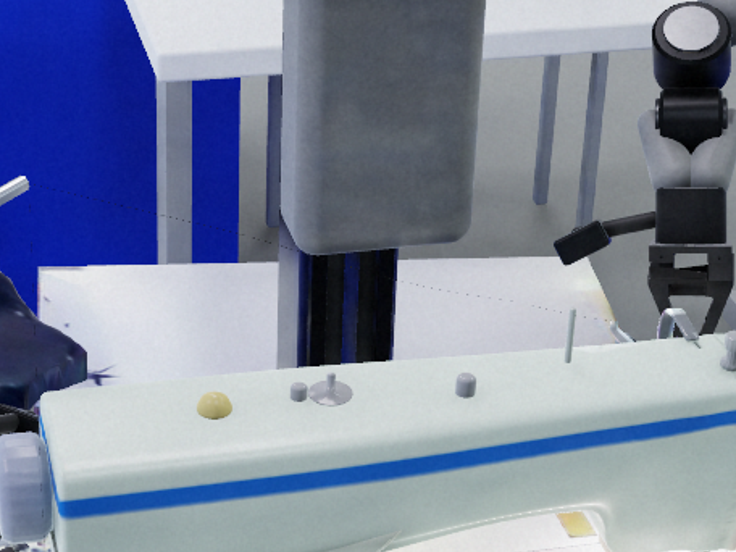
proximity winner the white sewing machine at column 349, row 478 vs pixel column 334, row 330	white sewing machine at column 349, row 478
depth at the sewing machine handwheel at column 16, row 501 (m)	1.29
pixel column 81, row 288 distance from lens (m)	2.45
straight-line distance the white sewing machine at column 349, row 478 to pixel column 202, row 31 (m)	1.26
